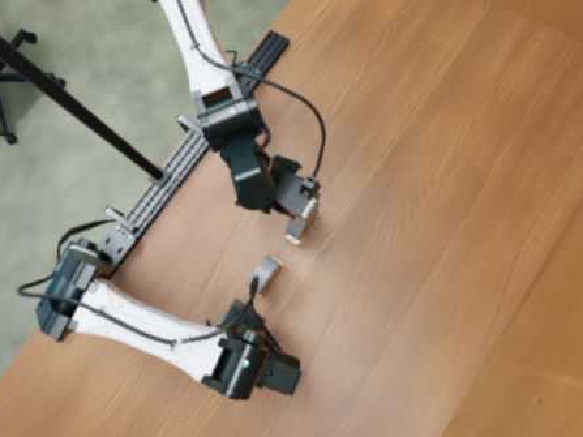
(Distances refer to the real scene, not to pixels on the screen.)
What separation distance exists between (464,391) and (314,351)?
0.953ft

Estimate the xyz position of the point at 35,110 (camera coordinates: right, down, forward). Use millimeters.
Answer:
(-1307, -553, 1902)

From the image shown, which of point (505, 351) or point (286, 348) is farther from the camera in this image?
point (286, 348)

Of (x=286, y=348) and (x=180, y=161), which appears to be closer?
(x=286, y=348)

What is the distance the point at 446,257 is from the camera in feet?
2.694

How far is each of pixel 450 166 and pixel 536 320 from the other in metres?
0.350

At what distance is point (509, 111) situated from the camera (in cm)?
88.8

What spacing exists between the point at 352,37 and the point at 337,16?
0.077 m

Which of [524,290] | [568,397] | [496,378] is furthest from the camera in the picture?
[524,290]

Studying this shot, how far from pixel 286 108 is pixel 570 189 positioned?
2.093ft

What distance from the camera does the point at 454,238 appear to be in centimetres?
83.0

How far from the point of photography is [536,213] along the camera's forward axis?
0.827 meters

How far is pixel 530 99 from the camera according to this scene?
35.05 inches

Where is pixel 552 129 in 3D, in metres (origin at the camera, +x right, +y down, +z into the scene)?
(0.566, -0.193, 0.868)

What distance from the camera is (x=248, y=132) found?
0.570 m

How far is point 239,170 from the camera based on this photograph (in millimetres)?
523

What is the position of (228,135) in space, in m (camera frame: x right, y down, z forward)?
(-0.090, -0.119, 0.544)

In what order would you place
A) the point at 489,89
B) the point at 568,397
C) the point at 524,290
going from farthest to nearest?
the point at 489,89
the point at 524,290
the point at 568,397

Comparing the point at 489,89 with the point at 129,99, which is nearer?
the point at 489,89

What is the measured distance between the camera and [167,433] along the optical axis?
78.4cm

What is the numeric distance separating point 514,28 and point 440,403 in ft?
2.824

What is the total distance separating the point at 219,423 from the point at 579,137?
3.169 ft

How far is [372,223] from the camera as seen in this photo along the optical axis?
33.59 inches
